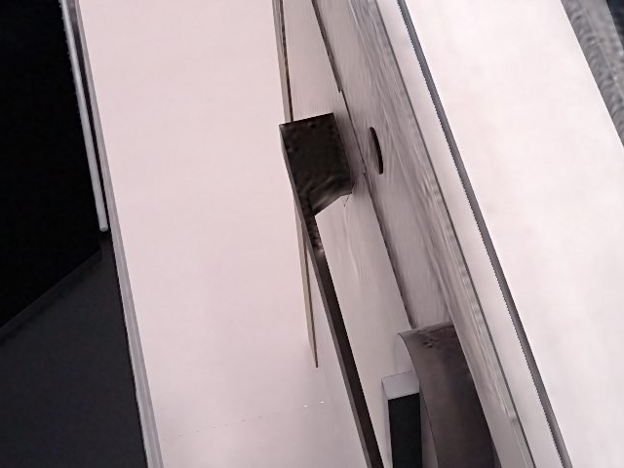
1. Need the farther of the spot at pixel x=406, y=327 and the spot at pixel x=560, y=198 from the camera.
The spot at pixel x=406, y=327
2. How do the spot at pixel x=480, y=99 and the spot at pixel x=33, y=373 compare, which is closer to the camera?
The spot at pixel x=33, y=373
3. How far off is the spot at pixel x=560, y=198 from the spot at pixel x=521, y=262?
1.8cm
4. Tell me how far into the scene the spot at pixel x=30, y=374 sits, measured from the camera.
21.9cm
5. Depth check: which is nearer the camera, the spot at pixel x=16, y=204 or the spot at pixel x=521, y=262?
The spot at pixel x=16, y=204
